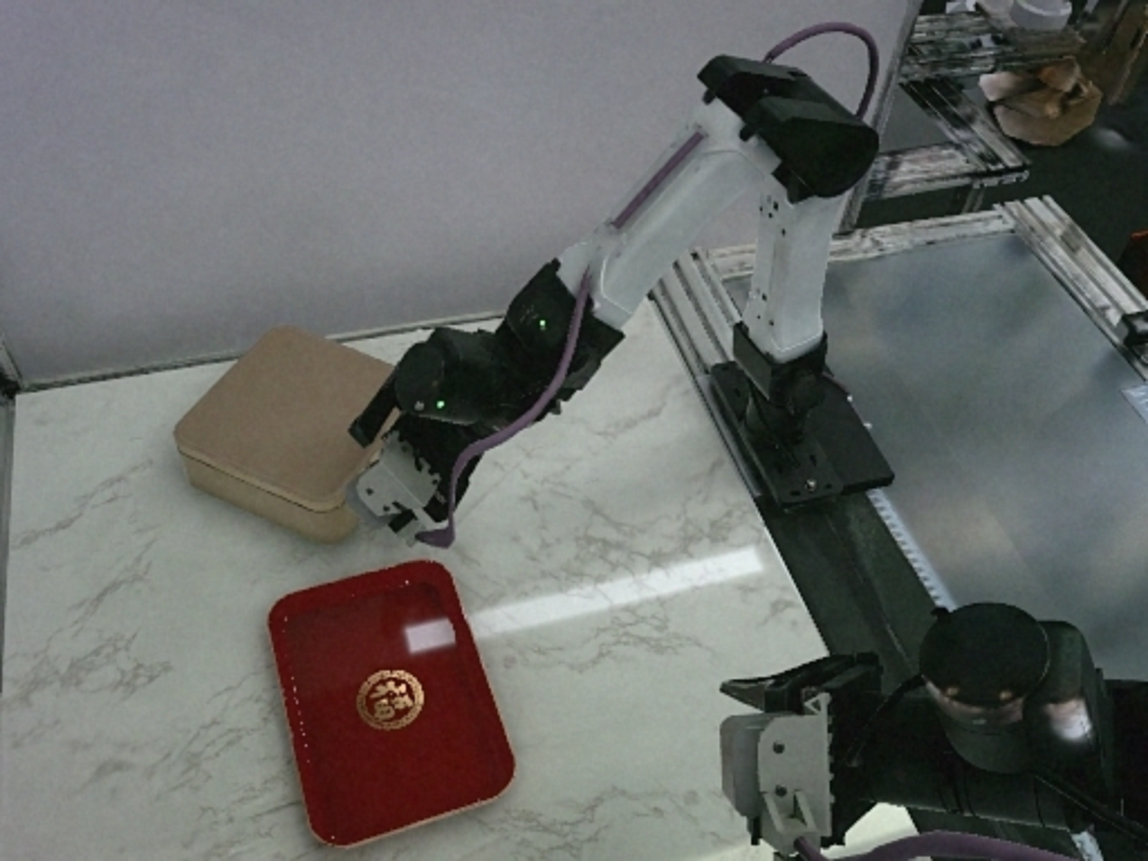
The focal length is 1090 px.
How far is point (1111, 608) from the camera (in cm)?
103.7
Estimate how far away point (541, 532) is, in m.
1.062
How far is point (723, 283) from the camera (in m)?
1.328
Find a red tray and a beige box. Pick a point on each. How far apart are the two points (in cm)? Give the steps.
Red tray: pixel (422, 732), depth: about 91.4 cm
Beige box: pixel (247, 496), depth: about 103.4 cm
Gap across the image: about 26.4 cm
Depth gap = 103.4 - 91.4 = 12.0 cm
Total distance = sqrt(gap across the image^2 + depth gap^2) = sqrt(26.4^2 + 12.0^2) = 29.0 cm
